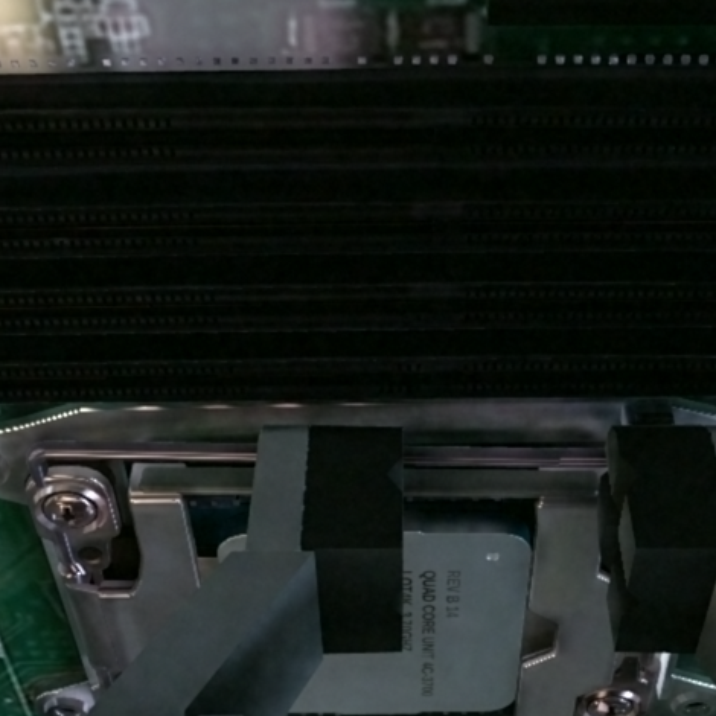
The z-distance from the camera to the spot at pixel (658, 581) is 11.5 cm.
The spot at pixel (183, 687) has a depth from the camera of 10.2 cm.
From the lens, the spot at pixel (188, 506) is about 14.9 cm away.
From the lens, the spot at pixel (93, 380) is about 13.3 cm away.
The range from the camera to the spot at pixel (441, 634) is 16.4 cm.
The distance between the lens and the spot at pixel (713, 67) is 11.1 cm.
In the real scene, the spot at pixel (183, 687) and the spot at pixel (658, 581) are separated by 4.5 cm, point to point.
